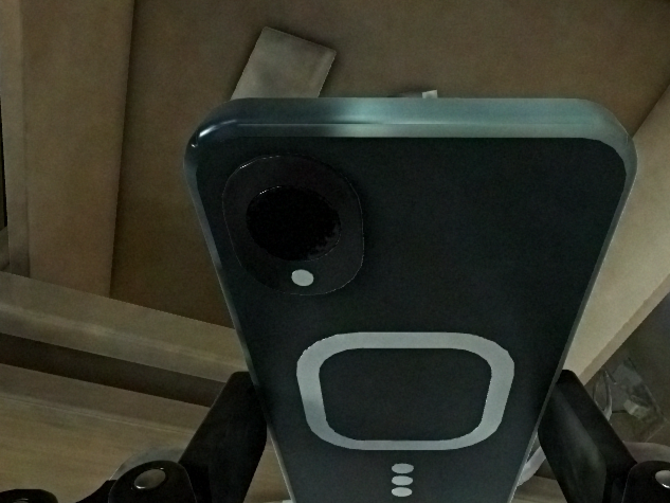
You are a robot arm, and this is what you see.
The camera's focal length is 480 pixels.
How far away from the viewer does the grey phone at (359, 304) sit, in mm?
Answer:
95 mm
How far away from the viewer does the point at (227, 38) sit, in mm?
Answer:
314 mm
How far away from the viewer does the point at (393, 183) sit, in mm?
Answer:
77 mm
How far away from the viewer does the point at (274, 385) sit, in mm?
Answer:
116 mm
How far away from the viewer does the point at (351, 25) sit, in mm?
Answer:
302 mm
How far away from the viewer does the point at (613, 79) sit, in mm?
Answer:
304 mm
